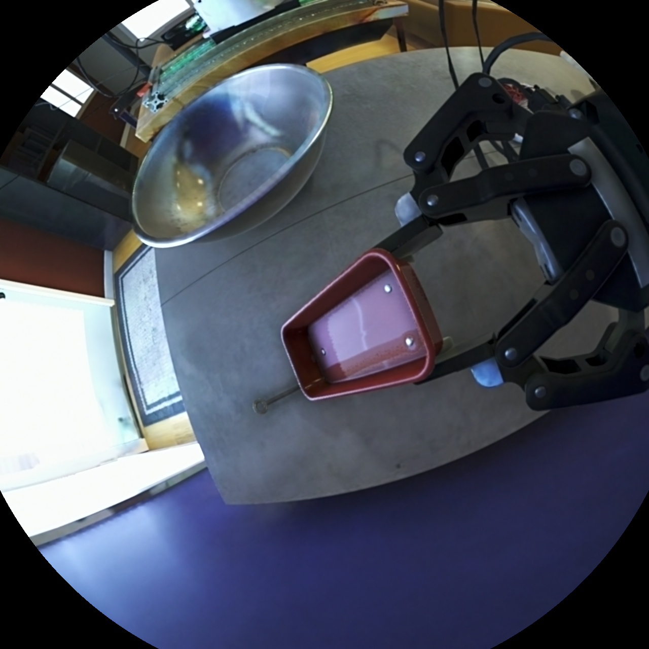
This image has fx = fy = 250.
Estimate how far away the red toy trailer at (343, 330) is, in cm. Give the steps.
Actual size ≈ 5.3 cm
Endpoints: (333, 279), (357, 394)
Apparent size = √((357 − 333)² + (394 − 279)²) = 117 px
Depth = focal length × actual size / apparent size = 250 × 5.3 / 117 = 11.3 cm
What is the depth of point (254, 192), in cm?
12.2
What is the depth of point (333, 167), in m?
0.194
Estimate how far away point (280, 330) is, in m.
0.193
